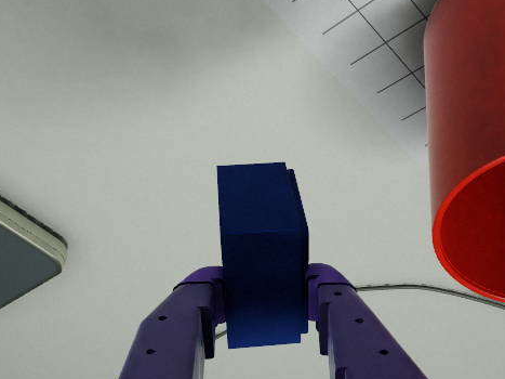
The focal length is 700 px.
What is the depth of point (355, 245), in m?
0.349
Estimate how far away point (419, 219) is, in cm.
33.0
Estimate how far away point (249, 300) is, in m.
0.155
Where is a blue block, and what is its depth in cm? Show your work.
Location: (277, 288)
Opposite edges: (259, 163), (271, 345)
Size in pixels = √((271 - 259)² + (345 - 163)²) = 182 px
True size ≈ 4.3 cm
Distance = focal length · true size / size in pixels = 700 · 4.3 / 182 = 16.5 cm
